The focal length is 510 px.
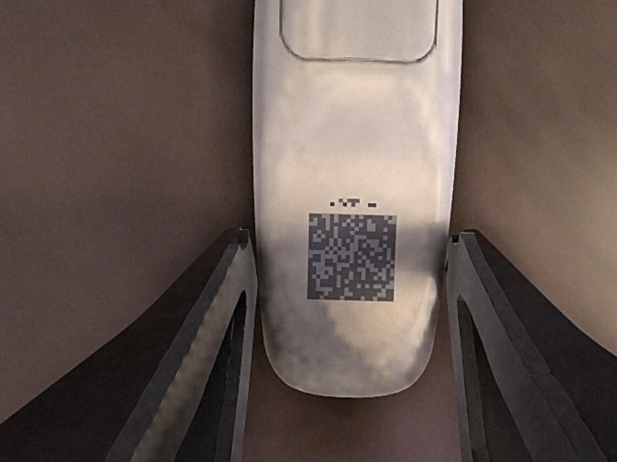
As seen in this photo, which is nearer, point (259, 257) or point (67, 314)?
point (259, 257)

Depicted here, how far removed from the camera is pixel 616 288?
114 mm

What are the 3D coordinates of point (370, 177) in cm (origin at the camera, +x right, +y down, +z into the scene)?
(1.2, -1.0, 9.5)

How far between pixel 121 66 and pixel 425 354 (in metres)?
0.087

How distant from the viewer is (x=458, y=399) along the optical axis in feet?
0.319

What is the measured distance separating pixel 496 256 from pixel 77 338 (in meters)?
0.097

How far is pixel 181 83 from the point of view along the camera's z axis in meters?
0.110

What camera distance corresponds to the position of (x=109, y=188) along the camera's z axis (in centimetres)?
11.7

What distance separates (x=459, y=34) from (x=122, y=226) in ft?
0.271

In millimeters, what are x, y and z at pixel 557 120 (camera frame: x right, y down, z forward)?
(54, -24, 106)

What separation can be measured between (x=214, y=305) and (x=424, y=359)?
0.157ft

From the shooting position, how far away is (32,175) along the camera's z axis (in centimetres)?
11.8

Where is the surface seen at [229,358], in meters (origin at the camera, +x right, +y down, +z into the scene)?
(-0.014, 0.023, 0.097)

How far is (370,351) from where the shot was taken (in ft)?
0.328

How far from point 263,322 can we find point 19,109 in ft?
0.230

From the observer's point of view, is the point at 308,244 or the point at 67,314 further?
the point at 67,314

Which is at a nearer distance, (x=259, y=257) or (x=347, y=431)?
(x=259, y=257)

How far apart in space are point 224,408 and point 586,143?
0.091 metres

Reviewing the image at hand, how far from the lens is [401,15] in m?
0.083

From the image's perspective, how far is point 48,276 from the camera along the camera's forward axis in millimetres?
123

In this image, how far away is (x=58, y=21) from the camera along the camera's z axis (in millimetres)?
109
